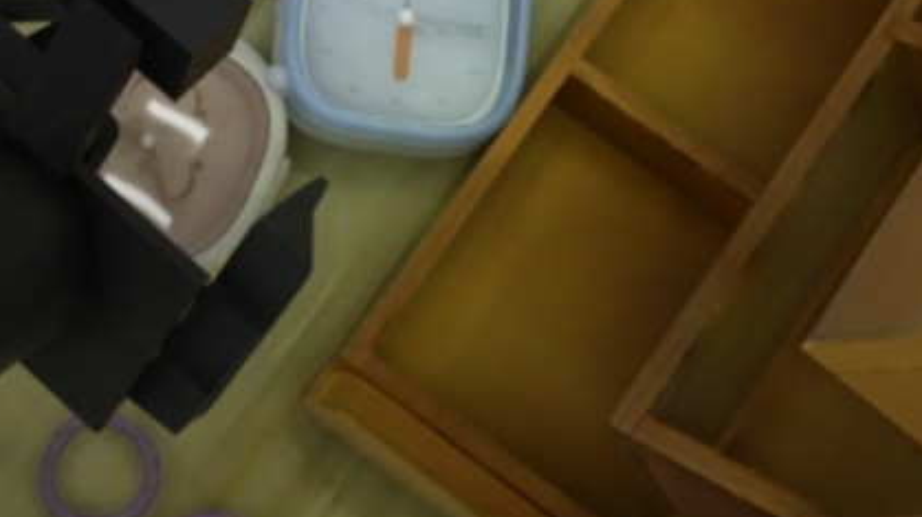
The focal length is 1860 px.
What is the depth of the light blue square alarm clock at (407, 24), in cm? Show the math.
Actual size ≈ 9.1 cm
Opposite edges: (275, 11), (528, 36)
Size in the image = √((528 − 275)² + (36 − 11)²) = 254 px
Depth = focal length × actual size / size in the image = 1860 × 9.1 / 254 = 66.6 cm
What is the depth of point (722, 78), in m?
0.702
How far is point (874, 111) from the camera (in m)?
0.497
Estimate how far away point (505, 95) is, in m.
0.664
